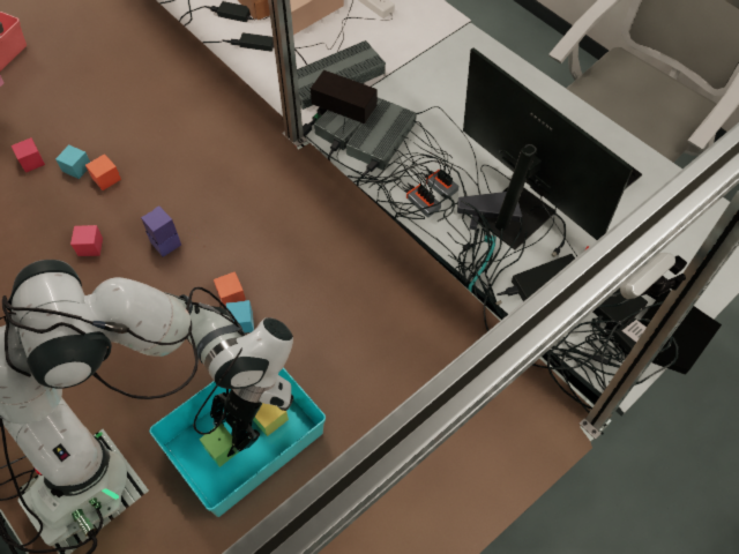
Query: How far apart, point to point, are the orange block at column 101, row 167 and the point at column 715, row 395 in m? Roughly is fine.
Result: Straight line: 2.1 m.
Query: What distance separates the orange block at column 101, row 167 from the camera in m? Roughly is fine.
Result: Roughly 2.2 m from the viewpoint.
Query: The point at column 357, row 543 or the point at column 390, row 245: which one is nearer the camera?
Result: The point at column 357, row 543 is closest.
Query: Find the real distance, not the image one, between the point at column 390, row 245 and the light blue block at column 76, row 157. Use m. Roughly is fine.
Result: They're about 0.9 m apart.
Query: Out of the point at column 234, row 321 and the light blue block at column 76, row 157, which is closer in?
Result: Pretty sure it's the point at column 234, row 321.
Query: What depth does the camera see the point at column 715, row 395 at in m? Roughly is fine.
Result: 2.7 m, roughly.
